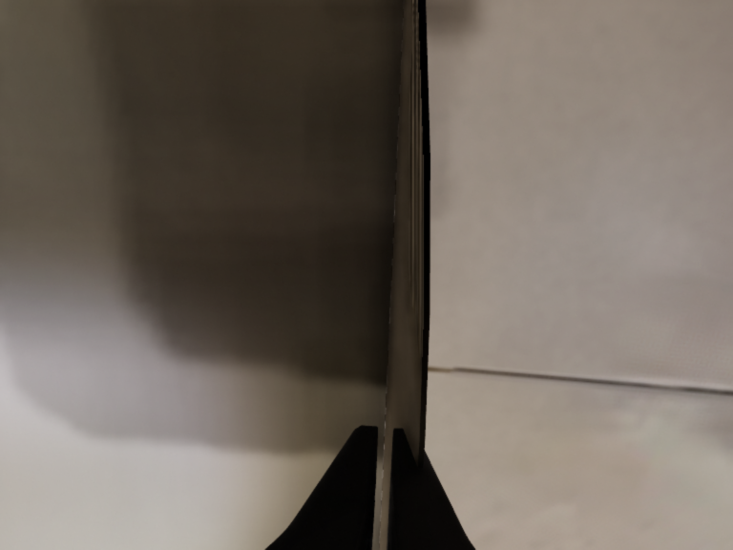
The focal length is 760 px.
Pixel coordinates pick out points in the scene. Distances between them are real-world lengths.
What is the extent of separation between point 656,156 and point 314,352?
0.203m

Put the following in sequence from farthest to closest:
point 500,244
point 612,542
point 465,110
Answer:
point 612,542 → point 500,244 → point 465,110

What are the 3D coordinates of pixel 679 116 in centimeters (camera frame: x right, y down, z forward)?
(11.4, -5.8, 27.6)

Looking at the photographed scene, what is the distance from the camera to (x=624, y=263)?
307 mm

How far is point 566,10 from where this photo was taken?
25.9 centimetres

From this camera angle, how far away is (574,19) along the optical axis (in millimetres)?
261

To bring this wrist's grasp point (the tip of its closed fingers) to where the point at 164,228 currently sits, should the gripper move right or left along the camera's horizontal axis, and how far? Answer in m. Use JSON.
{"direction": "left", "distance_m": 0.034}

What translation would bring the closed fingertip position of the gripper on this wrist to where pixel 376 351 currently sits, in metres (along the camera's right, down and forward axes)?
(-0.001, -0.015, 0.012)

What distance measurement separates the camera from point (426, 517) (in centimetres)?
8.3

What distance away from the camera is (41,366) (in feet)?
0.438

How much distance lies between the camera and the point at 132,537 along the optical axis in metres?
0.155

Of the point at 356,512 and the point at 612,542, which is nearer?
the point at 356,512

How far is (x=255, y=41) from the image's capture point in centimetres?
10.2

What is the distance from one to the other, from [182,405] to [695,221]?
9.14 inches

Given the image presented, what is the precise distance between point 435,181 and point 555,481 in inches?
6.67

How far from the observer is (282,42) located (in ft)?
0.336

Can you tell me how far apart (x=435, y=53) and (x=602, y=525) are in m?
0.253

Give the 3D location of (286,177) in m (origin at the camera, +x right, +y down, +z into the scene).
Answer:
(-0.012, -0.015, 0.112)

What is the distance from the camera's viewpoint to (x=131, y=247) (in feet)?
0.394

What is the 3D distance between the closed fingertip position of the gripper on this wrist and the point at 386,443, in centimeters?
1.9

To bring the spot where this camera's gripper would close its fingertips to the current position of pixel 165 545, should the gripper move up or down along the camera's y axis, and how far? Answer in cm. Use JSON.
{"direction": "down", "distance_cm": 2.8}

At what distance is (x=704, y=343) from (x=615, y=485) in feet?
0.290

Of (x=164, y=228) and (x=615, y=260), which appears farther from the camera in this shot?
(x=615, y=260)

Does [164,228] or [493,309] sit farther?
[493,309]

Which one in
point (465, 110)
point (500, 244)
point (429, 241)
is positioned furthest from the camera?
point (500, 244)

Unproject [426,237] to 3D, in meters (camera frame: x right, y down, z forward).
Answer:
(0.006, -0.004, 0.080)

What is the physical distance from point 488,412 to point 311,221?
0.253m
